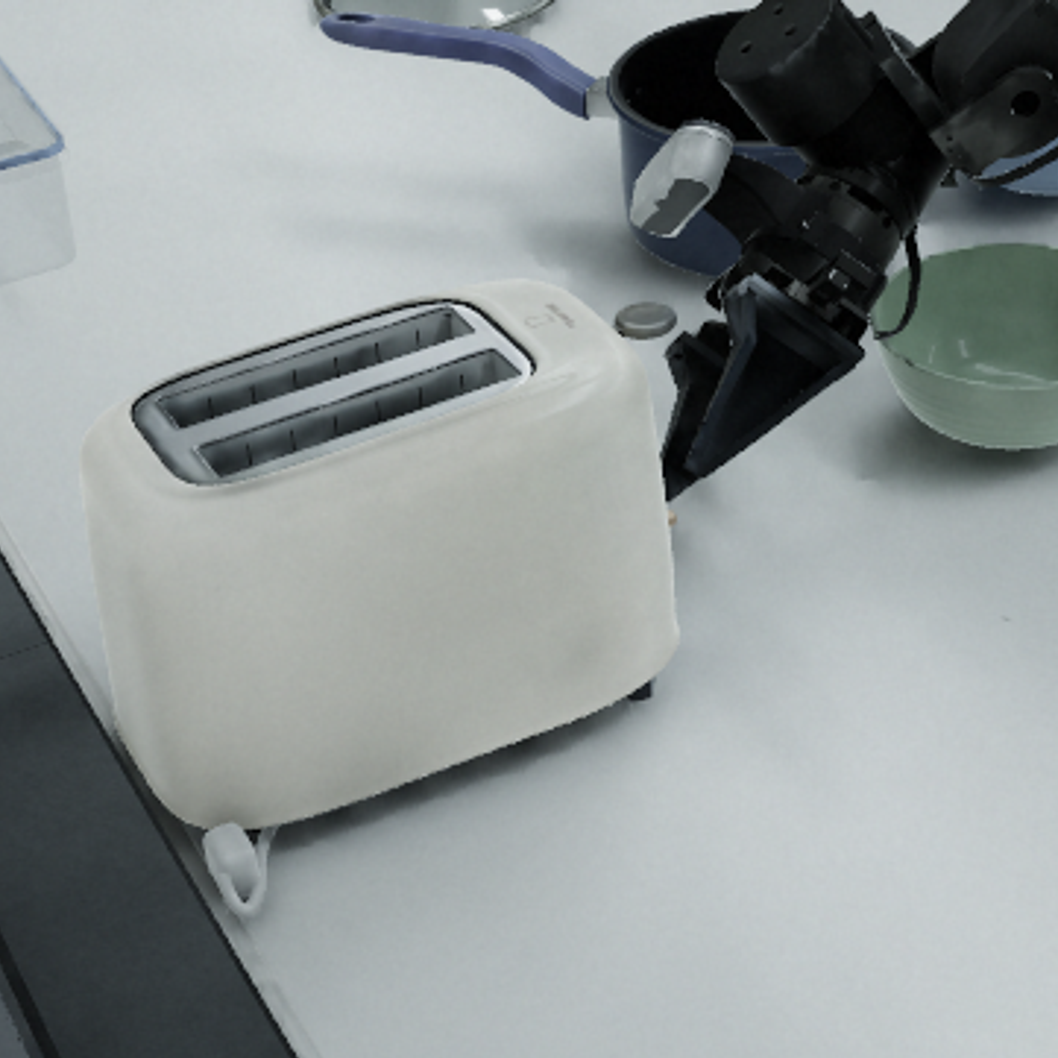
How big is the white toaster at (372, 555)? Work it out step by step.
Real size: about 24.5 cm
Opposite edges: (114, 700), (650, 401)
Size in pixels = sqrt((650 - 114)^2 + (700 - 401)^2) = 614 px
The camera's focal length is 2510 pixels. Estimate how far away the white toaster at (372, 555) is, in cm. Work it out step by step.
Depth = focal length * real size / size in pixels = 2510 * 24.5 / 614 = 100.2 cm
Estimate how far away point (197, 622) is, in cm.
94.3
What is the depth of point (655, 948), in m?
0.95
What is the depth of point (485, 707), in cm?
101.0
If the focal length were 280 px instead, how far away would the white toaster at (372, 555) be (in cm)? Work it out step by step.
Depth = focal length * real size / size in pixels = 280 * 24.5 / 614 = 11.2 cm
